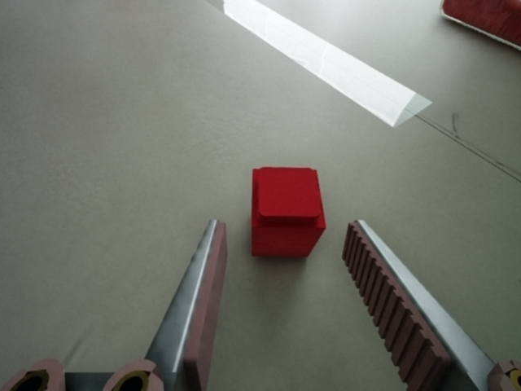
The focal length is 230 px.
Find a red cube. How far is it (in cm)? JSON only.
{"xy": [293, 221], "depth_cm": 9.9}
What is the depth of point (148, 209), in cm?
14.8
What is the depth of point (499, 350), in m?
0.110
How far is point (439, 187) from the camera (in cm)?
15.7
